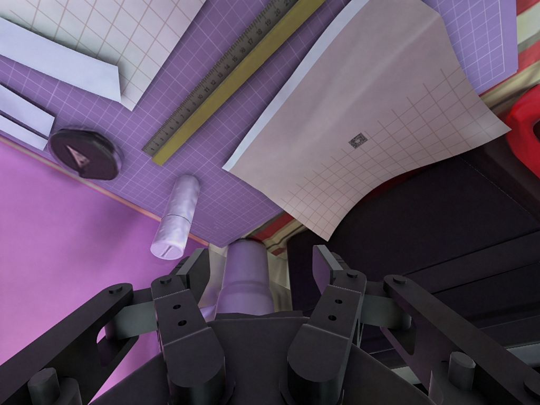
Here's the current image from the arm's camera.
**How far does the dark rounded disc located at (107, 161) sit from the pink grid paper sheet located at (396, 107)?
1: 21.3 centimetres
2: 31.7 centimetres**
2: 31.7 centimetres

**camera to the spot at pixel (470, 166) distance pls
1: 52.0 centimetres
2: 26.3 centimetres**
2: 26.3 centimetres

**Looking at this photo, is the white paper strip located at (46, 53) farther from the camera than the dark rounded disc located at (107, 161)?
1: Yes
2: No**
2: No

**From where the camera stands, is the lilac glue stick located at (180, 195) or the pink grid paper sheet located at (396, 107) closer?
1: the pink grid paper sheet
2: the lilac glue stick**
1: the pink grid paper sheet

